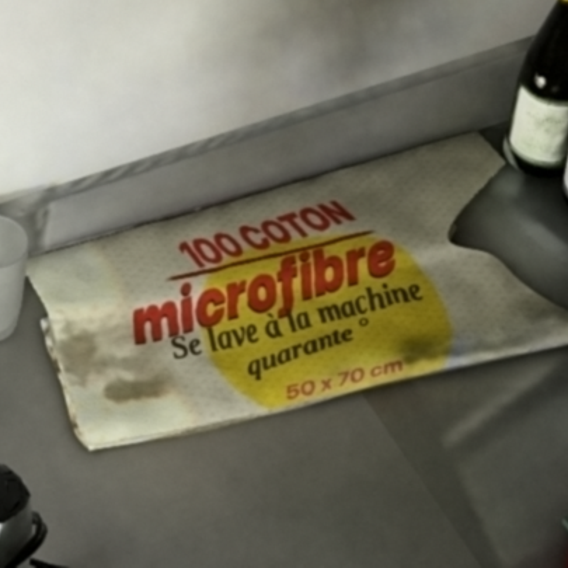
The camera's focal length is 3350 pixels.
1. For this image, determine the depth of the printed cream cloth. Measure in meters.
3.34 m
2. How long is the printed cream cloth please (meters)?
0.46 m
